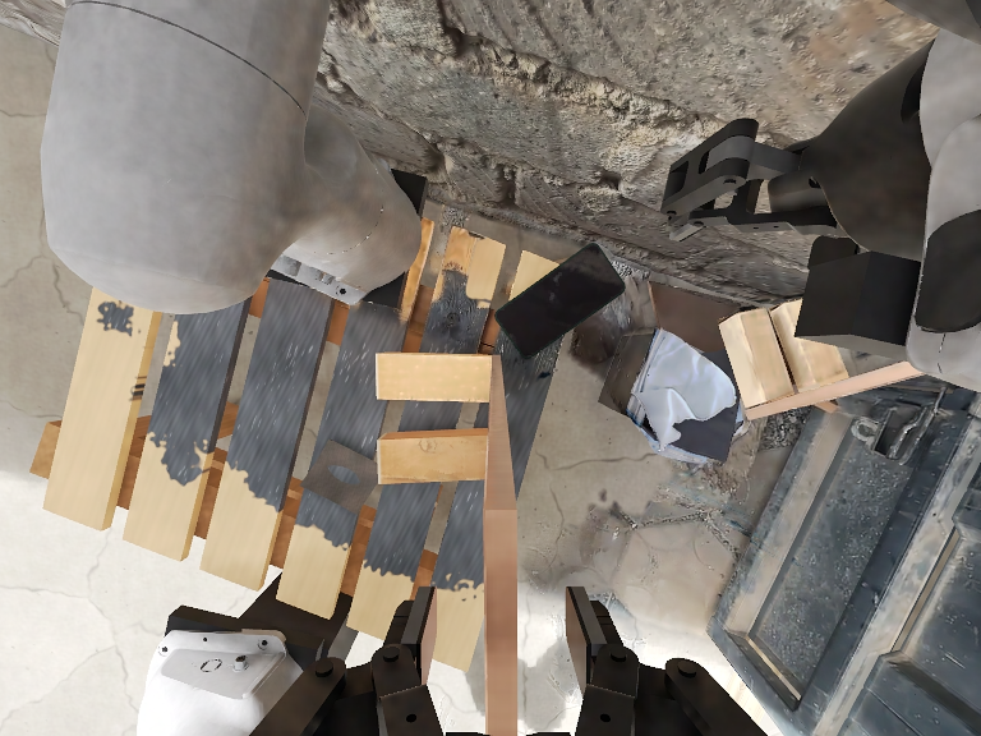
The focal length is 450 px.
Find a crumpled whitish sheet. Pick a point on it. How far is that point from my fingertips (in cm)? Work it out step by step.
Where the fingertips would meet: pixel (501, 613), depth ≈ 17.8 cm
Crumpled whitish sheet: pixel (699, 385), depth ≈ 80.6 cm
Forward = object depth - fingertip depth = 80.6 - 17.8 = 62.8 cm
Right of the fingertips ≈ 36.9 cm
Down from the fingertips ≈ -6.6 cm
Straight-line distance = √(forward² + right² + down²) = √(62.8² + 36.9² + (-6.6)²) = 73.1 cm
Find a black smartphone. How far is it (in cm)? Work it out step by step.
Pixel: (529, 336)
Edges: (508, 338), (611, 264)
Size in pixels = √((611 - 508)² + (338 - 264)²) = 127 px
Physical size ≈ 16.9 cm
Distance from the camera = focal length × physical size / size in pixels = 450 × 16.9 / 127 = 59.9 cm
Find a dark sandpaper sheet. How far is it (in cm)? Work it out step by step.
Pixel: (353, 495)
Edges: (315, 462), (371, 490)
Size in pixels = √((371 - 315)² + (490 - 462)²) = 63 px
Physical size ≈ 8.8 cm
Distance from the camera = focal length × physical size / size in pixels = 450 × 8.8 / 63 = 62.9 cm
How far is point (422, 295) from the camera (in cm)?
64.2
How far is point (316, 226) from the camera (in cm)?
33.0
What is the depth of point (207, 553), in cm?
64.7
